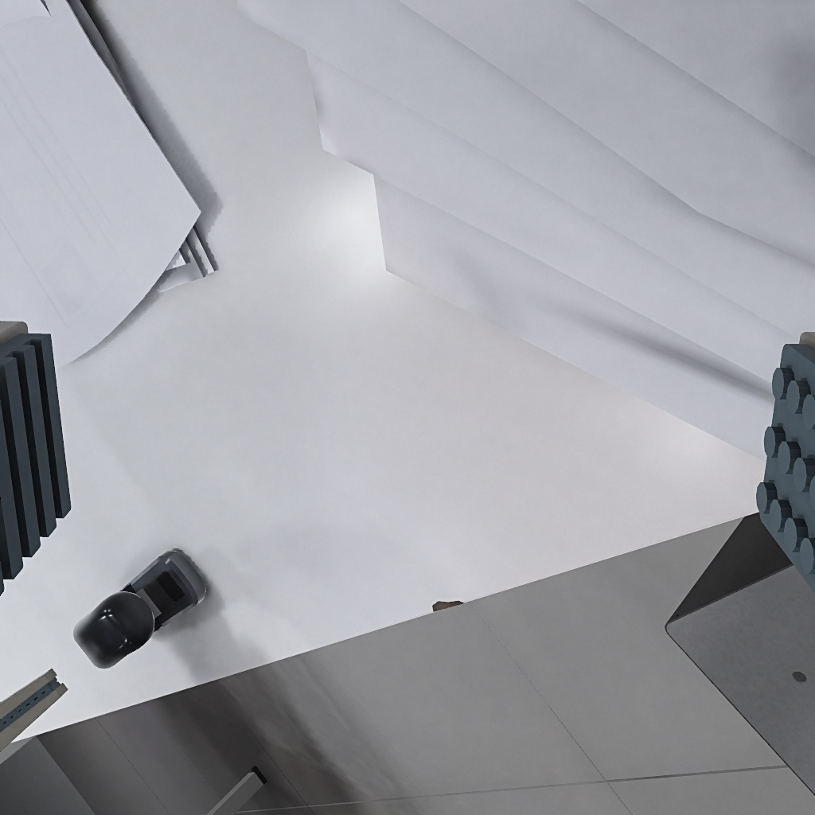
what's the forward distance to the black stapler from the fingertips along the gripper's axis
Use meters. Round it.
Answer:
About 0.29 metres
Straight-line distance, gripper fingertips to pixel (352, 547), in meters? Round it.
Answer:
About 0.27 metres
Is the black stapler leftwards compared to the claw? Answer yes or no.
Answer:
Yes
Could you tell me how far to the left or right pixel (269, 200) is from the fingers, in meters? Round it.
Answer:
0.05 metres left
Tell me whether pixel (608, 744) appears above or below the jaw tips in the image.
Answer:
Below
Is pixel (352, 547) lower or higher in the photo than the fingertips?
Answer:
Lower
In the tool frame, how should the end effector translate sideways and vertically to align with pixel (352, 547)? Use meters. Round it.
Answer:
0.03 metres left, 0.14 metres down
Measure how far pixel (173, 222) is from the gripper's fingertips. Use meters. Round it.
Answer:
About 0.24 metres
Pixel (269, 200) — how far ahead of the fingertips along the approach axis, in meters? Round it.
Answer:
About 0.20 metres
